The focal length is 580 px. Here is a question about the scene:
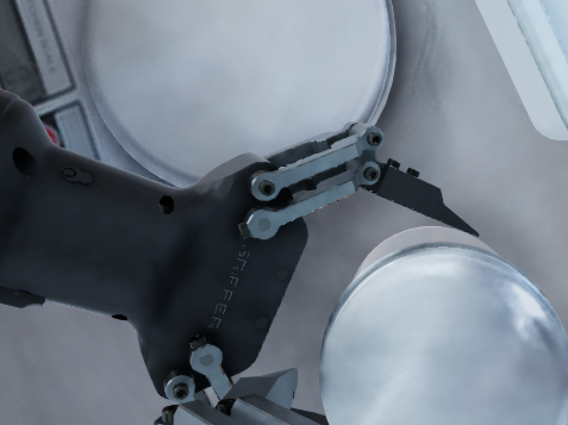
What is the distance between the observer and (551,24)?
0.191 meters

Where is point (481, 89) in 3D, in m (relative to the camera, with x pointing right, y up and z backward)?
(0.103, 0.064, -0.285)

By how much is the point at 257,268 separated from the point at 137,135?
109mm

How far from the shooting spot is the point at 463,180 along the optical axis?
28.8cm

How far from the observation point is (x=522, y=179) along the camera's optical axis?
0.282 metres

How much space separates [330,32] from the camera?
0.873ft

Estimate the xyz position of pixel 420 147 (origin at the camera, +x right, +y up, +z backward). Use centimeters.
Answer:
(7.2, 3.4, -29.2)

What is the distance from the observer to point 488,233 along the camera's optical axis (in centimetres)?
28.6

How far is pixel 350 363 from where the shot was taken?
0.675 feet

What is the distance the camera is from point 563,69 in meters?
0.188

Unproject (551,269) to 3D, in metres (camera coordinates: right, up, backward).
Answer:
(0.140, -0.030, -0.280)

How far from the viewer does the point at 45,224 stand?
0.599 ft

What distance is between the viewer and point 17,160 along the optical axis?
0.184 metres
